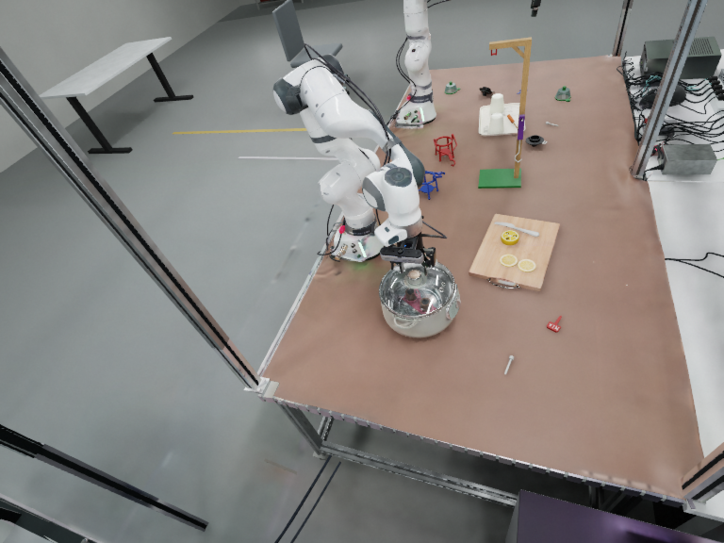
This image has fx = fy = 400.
Point 223,353 or the grey box at 699,160: which one is farther away from the camera? Return JSON.
Answer:
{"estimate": "grey box at 699,160"}
Need to know if the pot at 400,325 is further from the camera than the stand at 511,179. Return JSON.
Answer:
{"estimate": false}
Work out which of point 194,485 and the wooden cutting board at 508,275 is closer to the camera. Return JSON.
Answer:
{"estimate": "wooden cutting board at 508,275"}
Please identify which of point 687,503 and point 538,177 is nearest the camera. Return JSON.
Answer:
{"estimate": "point 687,503"}
